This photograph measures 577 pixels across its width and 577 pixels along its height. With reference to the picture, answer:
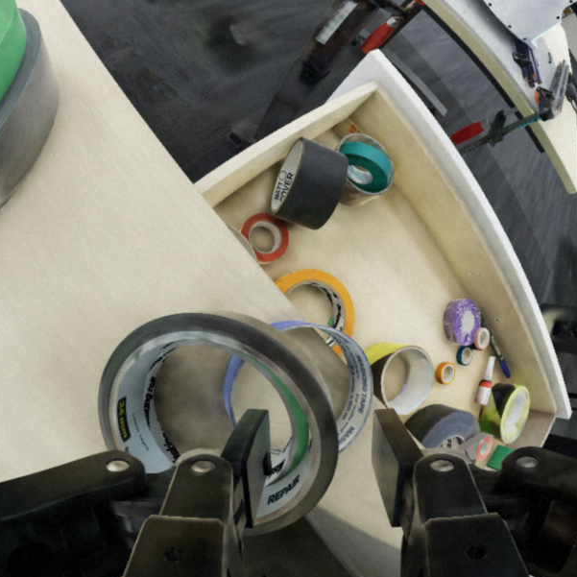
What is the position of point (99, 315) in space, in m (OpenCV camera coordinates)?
(-0.104, 0.016, 0.150)

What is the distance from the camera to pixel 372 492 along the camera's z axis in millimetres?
199

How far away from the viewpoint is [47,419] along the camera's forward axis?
13.4cm

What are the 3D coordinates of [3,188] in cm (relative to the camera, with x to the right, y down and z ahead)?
(-16.3, -5.1, 11.8)

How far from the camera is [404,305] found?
0.401m

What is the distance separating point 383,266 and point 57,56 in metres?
0.413

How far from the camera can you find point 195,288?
0.551 feet

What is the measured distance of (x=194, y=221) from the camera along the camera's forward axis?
0.555ft

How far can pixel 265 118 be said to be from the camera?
2.844 ft

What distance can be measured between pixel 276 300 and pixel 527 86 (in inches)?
20.66

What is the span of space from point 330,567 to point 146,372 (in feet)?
0.381

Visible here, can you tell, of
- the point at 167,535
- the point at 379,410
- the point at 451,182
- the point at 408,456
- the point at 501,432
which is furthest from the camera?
the point at 501,432

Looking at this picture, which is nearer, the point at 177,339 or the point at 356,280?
the point at 177,339

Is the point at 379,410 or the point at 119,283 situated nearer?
the point at 379,410

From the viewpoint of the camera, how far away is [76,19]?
2.685 ft

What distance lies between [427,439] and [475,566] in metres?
0.398

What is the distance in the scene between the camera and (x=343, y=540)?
13.3 cm
